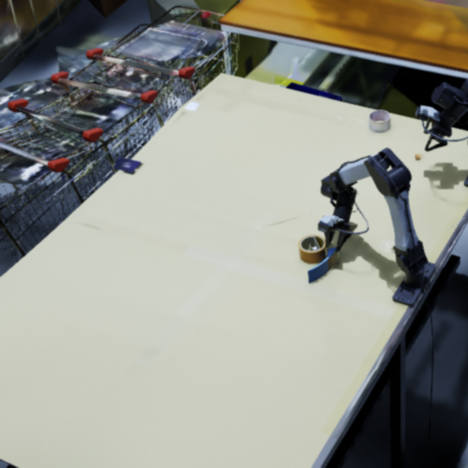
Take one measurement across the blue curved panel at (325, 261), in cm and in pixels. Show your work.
Physical size ≈ 14.3 cm
Opposite edges: (310, 282), (336, 247)
Size in pixels = √((336 - 310)² + (282 - 247)²) = 44 px
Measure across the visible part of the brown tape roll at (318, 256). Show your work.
Physical size ≈ 8.9 cm
Opposite edges: (299, 249), (326, 249)
Size in pixels = 326 - 299 = 27 px
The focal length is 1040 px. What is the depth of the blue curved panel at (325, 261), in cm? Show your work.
Distance from the camera = focal length × physical size / size in pixels = 1040 × 14.3 / 44 = 338.0 cm
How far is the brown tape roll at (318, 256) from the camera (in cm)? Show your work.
Distance from the camera = focal length × physical size / size in pixels = 1040 × 8.9 / 27 = 342.8 cm
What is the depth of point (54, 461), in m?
2.864
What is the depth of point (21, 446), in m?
2.911
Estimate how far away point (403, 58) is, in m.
4.326
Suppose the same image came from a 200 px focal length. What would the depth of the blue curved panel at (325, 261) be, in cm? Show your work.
Distance from the camera = focal length × physical size / size in pixels = 200 × 14.3 / 44 = 65.0 cm
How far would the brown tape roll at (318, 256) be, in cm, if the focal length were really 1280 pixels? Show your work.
Distance from the camera = focal length × physical size / size in pixels = 1280 × 8.9 / 27 = 421.9 cm
